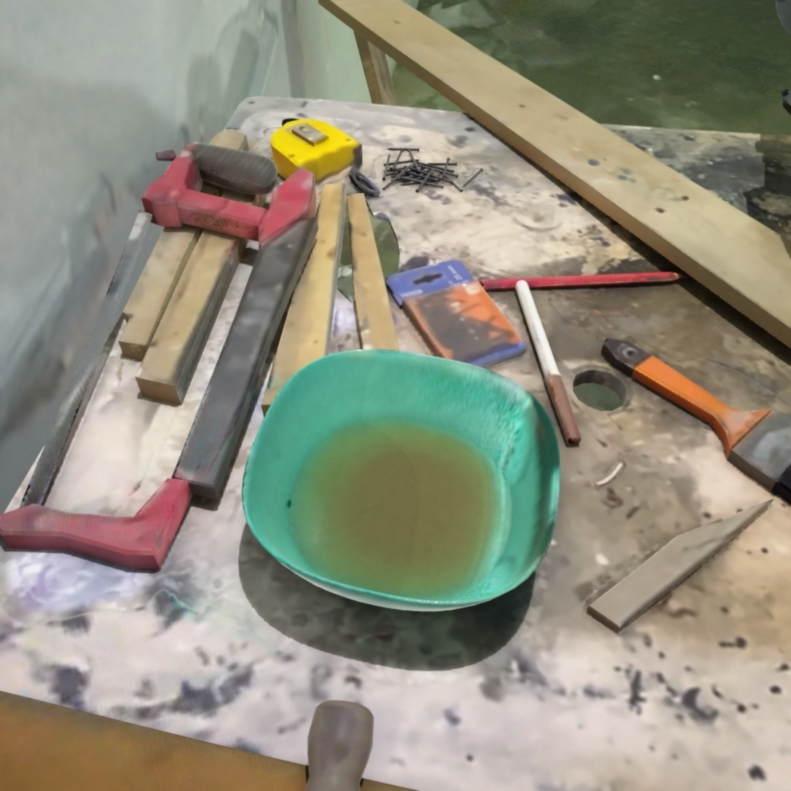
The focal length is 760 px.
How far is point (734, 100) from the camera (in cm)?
220.5
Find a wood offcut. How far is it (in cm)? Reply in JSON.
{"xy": [185, 347], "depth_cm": 52.9}
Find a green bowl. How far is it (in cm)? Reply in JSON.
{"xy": [476, 476], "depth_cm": 47.0}
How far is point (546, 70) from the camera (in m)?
2.304
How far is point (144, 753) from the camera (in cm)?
34.0
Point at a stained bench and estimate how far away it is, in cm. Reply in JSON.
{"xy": [601, 380], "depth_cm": 56.6}
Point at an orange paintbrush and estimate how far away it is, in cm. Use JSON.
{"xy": [750, 449], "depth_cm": 49.4}
